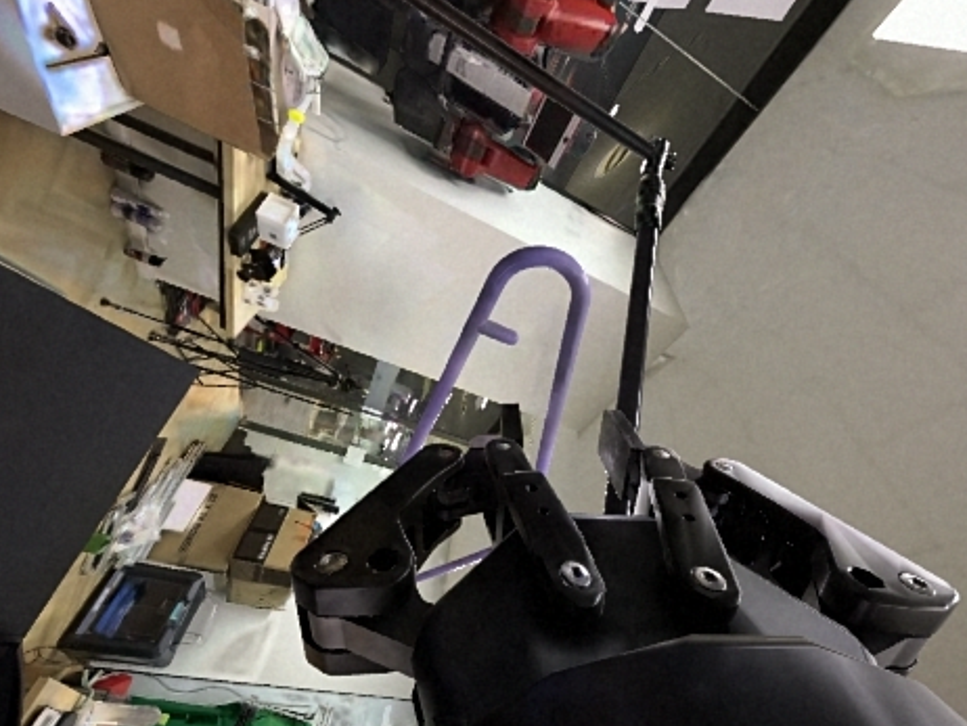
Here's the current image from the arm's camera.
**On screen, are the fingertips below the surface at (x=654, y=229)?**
yes

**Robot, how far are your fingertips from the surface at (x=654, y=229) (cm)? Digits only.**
35.1

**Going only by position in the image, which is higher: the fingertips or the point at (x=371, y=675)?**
the fingertips

